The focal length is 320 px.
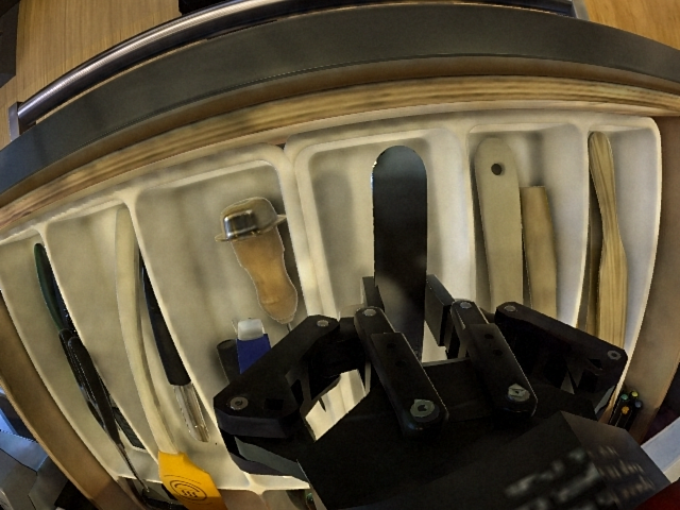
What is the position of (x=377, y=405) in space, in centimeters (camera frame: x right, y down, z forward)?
(1.0, 4.0, 8.0)

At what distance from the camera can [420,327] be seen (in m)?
0.163

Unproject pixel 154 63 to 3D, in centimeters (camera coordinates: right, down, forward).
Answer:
(-6.1, -6.4, 8.2)

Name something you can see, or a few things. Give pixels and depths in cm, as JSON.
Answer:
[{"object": "green knife", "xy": [47, 272], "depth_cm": 20.8}, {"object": "yellow spatula", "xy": [171, 465], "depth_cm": 22.1}, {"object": "wooden handled utensil", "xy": [278, 303], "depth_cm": 20.3}, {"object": "black scissors", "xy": [100, 413], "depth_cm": 19.7}]

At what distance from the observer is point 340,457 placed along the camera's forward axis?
6.4cm

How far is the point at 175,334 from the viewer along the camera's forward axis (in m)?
0.187

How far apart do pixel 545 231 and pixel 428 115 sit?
0.422ft

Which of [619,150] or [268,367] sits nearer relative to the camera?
[268,367]

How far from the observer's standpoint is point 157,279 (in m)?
0.176

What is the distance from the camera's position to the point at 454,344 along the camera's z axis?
0.125 meters

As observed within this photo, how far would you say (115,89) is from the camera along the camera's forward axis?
0.275ft

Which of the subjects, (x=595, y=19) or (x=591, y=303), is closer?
(x=591, y=303)

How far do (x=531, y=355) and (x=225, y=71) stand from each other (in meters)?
0.154

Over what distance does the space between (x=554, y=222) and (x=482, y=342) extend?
16.8 cm

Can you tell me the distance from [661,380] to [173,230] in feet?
1.474

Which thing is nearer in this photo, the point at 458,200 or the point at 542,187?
the point at 458,200

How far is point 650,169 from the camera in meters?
0.168

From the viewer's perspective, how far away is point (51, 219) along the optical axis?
16.0 centimetres
